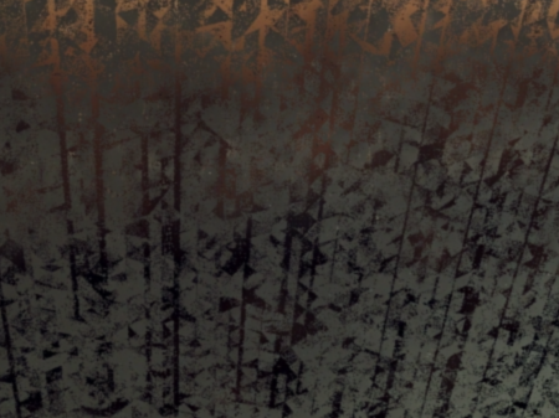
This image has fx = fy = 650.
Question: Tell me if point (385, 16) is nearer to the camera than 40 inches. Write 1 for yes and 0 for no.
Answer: 1

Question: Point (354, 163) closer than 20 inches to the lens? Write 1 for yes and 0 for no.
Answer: 0

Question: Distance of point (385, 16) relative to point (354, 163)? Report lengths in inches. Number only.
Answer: 6.3

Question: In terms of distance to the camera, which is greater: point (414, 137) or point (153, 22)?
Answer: point (414, 137)

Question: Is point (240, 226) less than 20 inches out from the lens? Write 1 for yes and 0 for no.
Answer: 0

